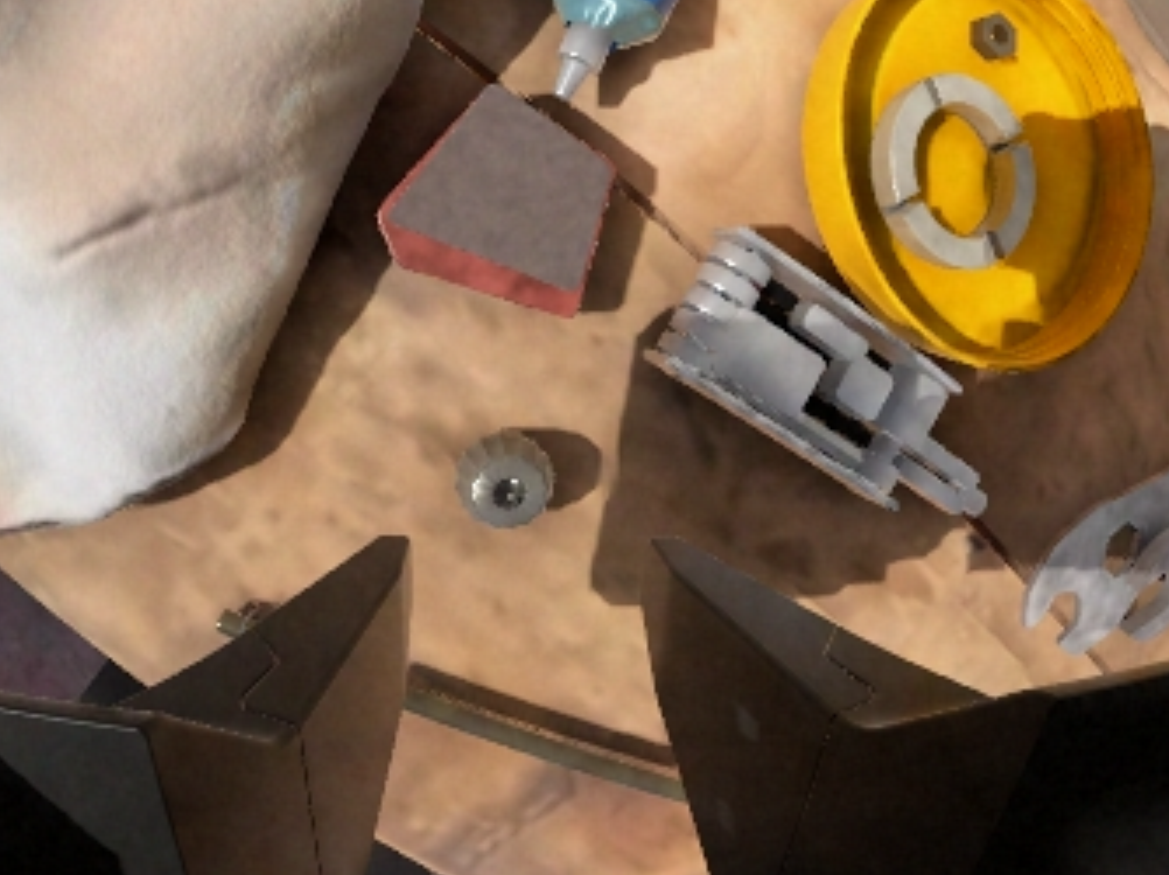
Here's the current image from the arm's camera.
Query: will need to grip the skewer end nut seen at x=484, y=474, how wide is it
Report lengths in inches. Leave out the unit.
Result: 0.7
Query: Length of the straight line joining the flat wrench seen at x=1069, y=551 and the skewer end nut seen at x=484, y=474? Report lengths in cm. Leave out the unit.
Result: 15.3
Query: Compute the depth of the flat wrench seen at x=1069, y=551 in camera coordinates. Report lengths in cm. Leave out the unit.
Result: 17.3
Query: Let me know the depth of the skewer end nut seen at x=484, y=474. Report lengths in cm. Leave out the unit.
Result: 14.8
